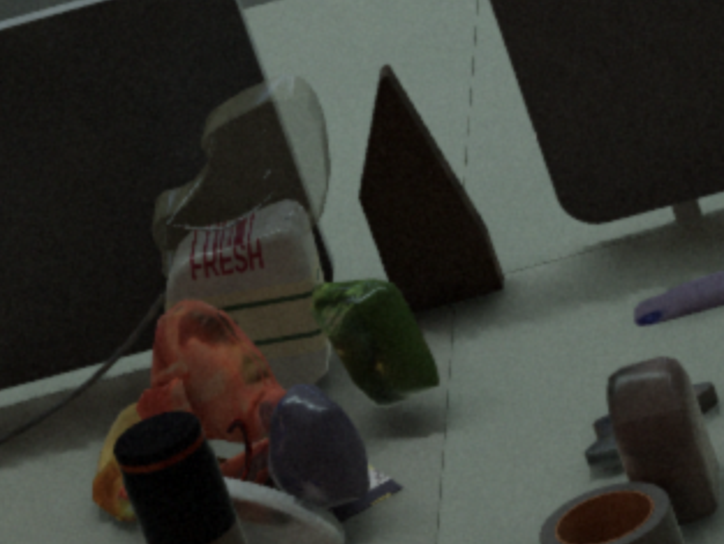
The estimated depth of the cylindrical container at pixel <209, 533> from the camera is 4.45m.
The distance between the camera and the dark brown block at pixel <447, 230> comes out to 4.87m.
The point at <308, 10> is at a depth of 5.57m.
The distance from the camera to the point at <84, 410> is 4.95m.
By my estimate, the point at <415, 332> is 4.71m from the camera.
Straight-line distance, the dark brown block at pixel <447, 230> to the cylindrical container at pixel <209, 533>: 0.52m.
Seen from the camera, the point at <604, 318> lies at a depth of 4.79m.
In the real scene, the point at <604, 318> and the point at <530, 174> are separated by 0.32m, point to point.
